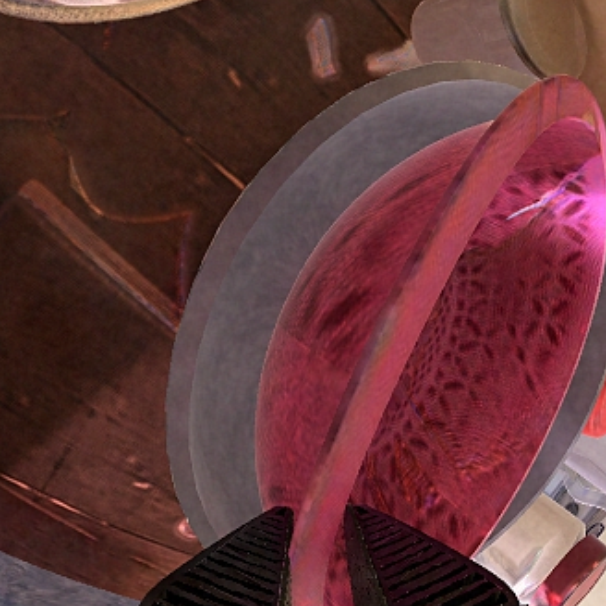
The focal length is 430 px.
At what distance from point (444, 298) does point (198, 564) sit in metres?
0.225

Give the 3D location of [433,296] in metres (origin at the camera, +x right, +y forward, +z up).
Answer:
(0.025, 0.080, 0.002)

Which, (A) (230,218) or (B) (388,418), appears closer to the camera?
(A) (230,218)

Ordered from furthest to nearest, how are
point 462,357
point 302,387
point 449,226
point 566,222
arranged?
point 462,357 > point 566,222 > point 302,387 > point 449,226

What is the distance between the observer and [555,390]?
0.847 feet

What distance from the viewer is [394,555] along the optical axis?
0.078 meters

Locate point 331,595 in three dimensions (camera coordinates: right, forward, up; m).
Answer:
(0.014, 0.163, -0.132)

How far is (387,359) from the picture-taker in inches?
2.98

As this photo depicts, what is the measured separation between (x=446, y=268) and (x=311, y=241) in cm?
21.7

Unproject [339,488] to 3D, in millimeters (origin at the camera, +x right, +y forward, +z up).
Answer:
(7, 80, -37)

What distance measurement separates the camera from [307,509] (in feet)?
0.245

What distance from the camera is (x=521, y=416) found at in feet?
0.877

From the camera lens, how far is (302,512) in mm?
75

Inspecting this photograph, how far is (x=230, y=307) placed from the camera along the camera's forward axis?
0.261 m

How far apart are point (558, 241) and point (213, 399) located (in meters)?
0.226

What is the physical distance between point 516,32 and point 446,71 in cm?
12.5

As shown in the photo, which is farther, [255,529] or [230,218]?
[230,218]

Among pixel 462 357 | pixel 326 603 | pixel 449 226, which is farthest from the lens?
pixel 462 357

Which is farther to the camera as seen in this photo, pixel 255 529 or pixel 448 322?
pixel 448 322

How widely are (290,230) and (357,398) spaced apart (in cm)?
21.6

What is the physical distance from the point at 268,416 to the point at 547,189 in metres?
0.187

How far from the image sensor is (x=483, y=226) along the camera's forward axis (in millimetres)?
233

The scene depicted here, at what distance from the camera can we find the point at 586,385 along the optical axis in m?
0.276
